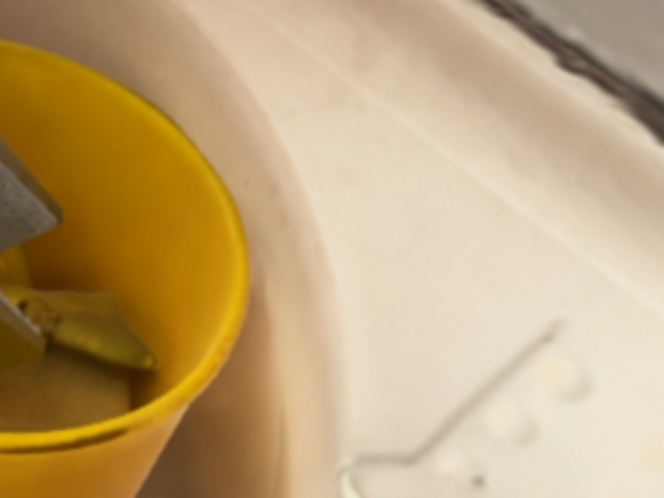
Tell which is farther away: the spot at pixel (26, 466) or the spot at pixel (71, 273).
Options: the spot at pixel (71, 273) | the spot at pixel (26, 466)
the spot at pixel (71, 273)
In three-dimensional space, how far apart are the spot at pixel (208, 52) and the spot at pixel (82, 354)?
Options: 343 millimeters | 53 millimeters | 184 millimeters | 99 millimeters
99 millimeters
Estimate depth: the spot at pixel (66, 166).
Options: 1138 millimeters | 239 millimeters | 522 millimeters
522 millimeters
